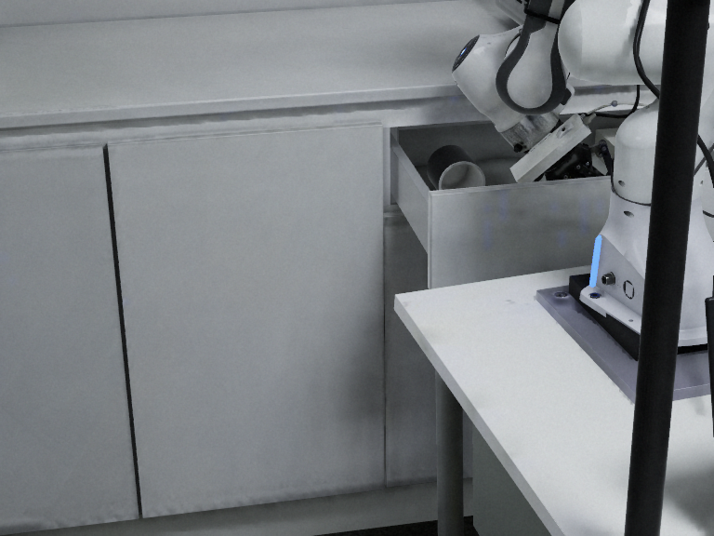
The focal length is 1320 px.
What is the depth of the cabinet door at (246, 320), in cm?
227.4
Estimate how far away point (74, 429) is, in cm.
229.2
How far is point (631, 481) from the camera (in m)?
1.211
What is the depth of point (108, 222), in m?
2.151
